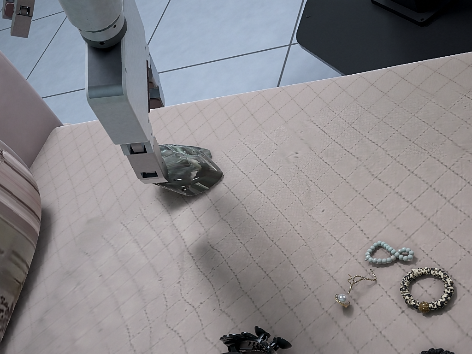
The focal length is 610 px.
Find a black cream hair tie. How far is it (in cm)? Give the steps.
Location: (417, 273)
Opposite edges: (414, 308), (438, 268)
Apparent size = √((438 − 414)² + (308 − 268)²) = 47 px
True size ≈ 5.5 cm
Depth = focal length × true size ÷ apparent size = 610 × 5.5 ÷ 47 = 71.4 cm
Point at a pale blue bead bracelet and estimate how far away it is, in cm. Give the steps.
Location: (410, 257)
Opposite edges: (367, 249), (408, 259)
Apparent size = √((408 − 367)² + (259 − 249)²) = 42 px
True size ≈ 5.3 cm
Depth = focal length × true size ÷ apparent size = 610 × 5.3 ÷ 42 = 77.0 cm
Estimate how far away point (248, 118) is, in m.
1.03
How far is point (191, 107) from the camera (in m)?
1.13
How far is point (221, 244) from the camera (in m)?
0.88
